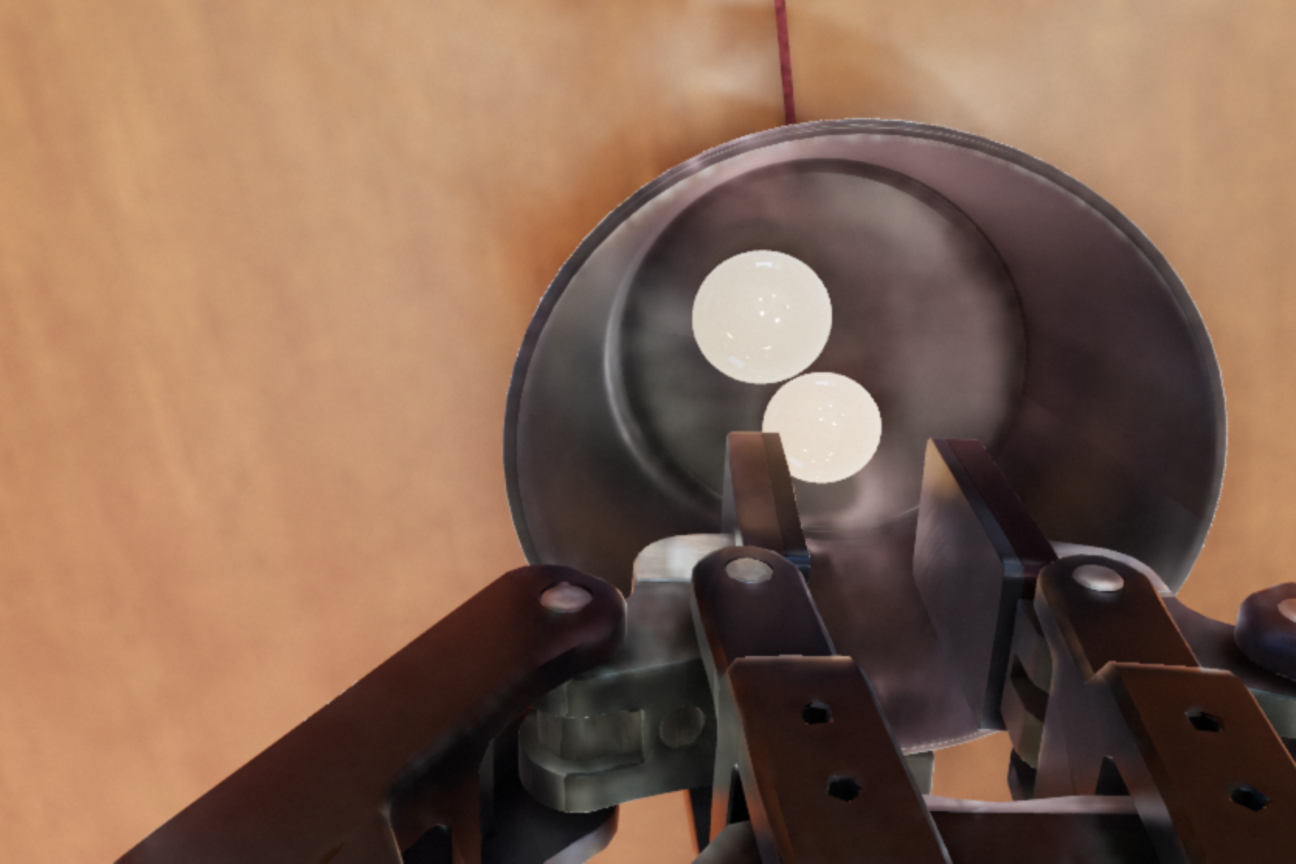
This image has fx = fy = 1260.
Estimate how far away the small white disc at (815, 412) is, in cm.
19.1
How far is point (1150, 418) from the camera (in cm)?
16.7
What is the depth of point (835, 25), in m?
0.178
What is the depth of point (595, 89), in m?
0.180
